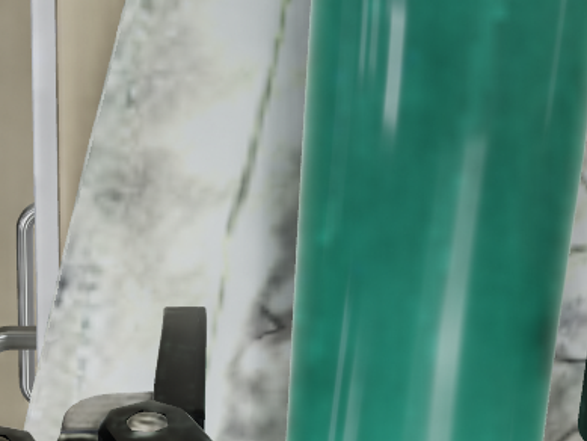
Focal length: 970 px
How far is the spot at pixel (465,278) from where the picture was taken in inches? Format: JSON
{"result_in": 6.3}
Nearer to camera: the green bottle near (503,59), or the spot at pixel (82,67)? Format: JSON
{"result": "green bottle near (503,59)"}
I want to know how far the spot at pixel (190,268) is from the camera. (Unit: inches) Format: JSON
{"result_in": 7.3}
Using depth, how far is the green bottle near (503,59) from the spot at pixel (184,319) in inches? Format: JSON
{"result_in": 2.5}
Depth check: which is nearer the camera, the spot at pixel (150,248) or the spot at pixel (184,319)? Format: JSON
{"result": "spot at pixel (184,319)"}
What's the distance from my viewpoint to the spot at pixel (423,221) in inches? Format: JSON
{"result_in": 6.1}
